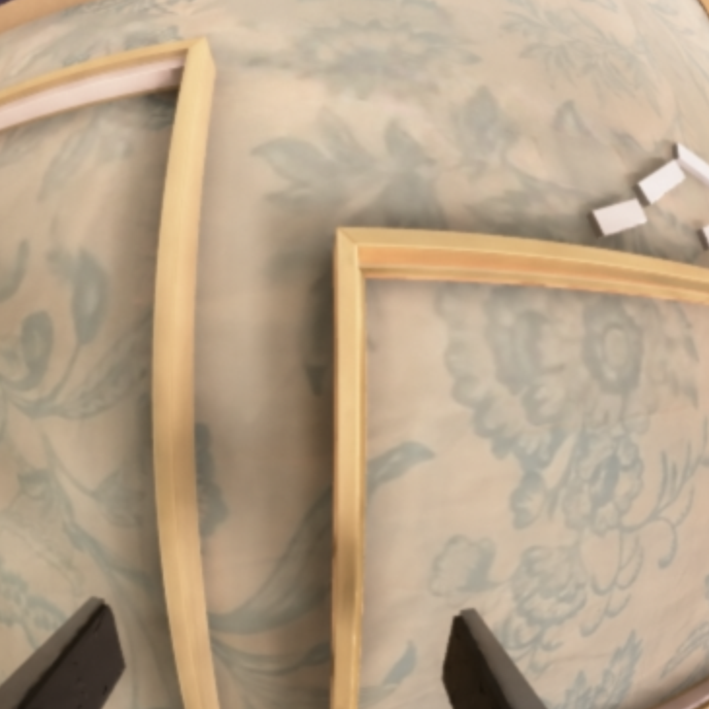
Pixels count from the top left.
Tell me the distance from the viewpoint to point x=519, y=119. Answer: 146 millimeters
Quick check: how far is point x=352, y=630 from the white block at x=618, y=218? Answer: 173 millimeters
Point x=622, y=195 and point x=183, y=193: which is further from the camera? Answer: point x=622, y=195
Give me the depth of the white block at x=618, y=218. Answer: 140 millimeters
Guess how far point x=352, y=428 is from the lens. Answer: 106 millimeters
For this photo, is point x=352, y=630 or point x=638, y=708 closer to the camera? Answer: point x=352, y=630
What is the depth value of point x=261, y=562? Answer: 120 millimeters
